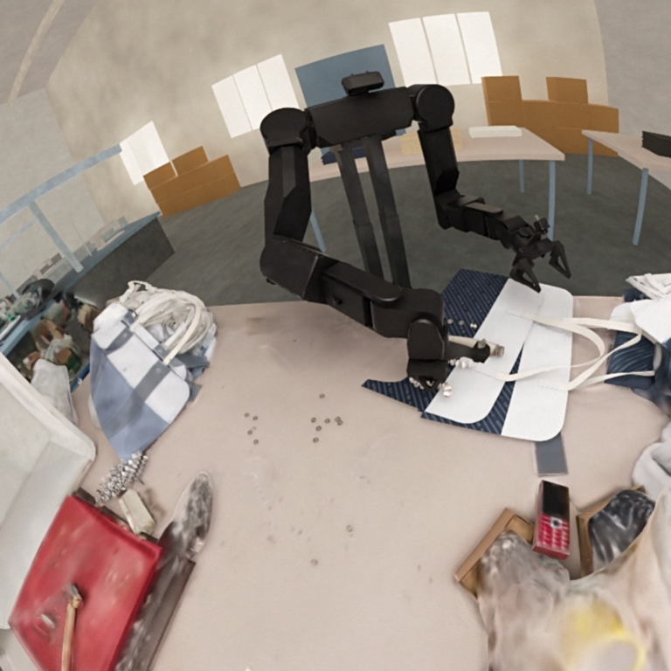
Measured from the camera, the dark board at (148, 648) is 12.8 in away.
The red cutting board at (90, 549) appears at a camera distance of 18.4 in.
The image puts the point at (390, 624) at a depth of 13.4 in.
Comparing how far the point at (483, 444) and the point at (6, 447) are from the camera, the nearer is the point at (483, 444).
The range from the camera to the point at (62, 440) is 31.7 in.
